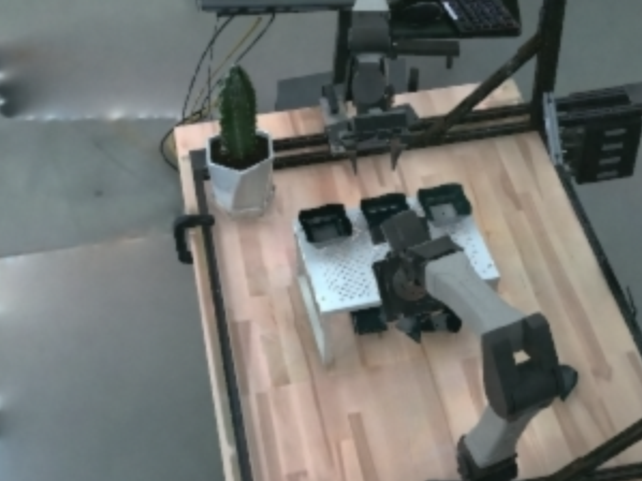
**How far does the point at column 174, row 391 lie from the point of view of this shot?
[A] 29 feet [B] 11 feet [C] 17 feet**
[B]

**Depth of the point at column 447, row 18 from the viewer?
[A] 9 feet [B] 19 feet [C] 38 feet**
[A]

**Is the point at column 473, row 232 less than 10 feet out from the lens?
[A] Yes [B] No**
[A]

